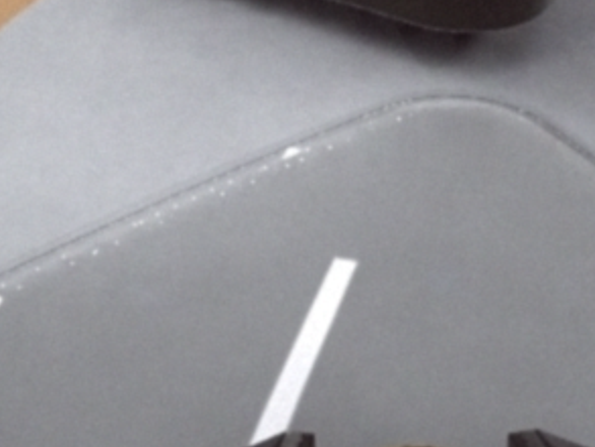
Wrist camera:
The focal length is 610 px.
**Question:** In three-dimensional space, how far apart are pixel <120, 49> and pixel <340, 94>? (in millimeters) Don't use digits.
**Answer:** One hundred twelve millimetres.

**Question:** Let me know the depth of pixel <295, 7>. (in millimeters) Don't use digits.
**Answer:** Two hundred seventy-nine millimetres.

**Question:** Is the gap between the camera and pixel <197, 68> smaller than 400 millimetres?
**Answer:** Yes.

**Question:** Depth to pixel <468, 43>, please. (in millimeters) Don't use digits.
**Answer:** Two hundred forty-four millimetres.

